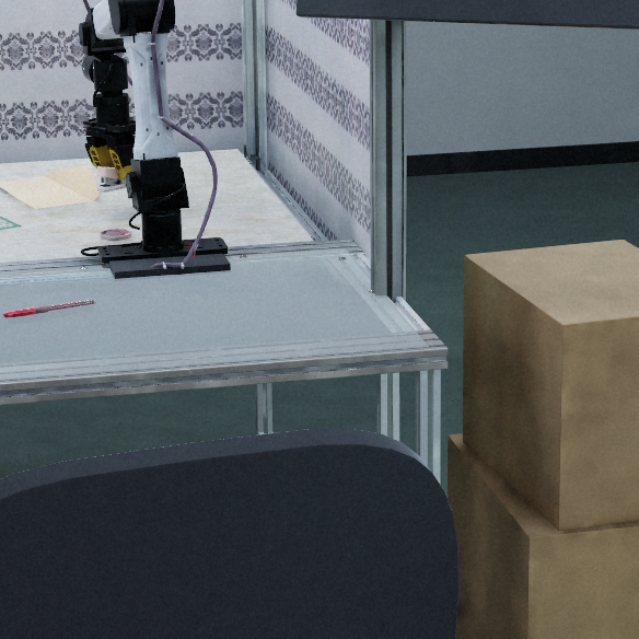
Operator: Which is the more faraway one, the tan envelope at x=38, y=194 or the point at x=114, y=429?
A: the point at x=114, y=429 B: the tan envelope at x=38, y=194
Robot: A
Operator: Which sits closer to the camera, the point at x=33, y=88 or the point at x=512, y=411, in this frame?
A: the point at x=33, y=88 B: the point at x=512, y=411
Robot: B
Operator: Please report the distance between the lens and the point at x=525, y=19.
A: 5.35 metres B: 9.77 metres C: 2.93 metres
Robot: C
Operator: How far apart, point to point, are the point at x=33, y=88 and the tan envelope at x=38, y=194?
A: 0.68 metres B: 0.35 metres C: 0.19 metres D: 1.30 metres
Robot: B
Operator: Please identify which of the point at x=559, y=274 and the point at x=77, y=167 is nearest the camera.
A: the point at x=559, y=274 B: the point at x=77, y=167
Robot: A
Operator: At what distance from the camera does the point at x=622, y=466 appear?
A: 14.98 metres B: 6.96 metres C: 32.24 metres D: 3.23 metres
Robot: D
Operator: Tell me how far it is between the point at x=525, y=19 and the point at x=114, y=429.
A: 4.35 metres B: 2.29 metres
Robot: B
